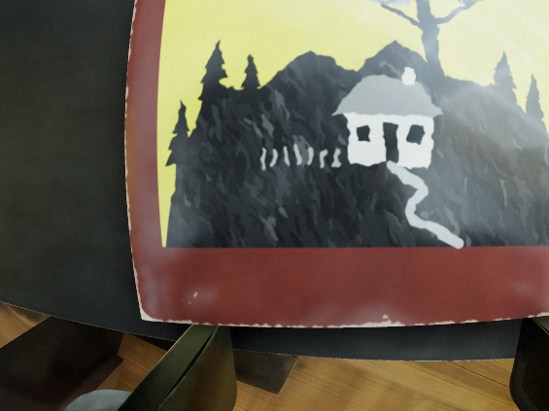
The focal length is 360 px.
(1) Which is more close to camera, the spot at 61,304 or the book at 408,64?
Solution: the book at 408,64
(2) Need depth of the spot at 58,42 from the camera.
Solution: 8.4 centimetres
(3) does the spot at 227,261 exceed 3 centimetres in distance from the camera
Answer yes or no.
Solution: yes
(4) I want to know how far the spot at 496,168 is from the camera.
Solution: 5.6 centimetres
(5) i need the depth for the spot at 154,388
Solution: 4.6 centimetres
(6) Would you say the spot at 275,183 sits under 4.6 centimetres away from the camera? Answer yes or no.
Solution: no
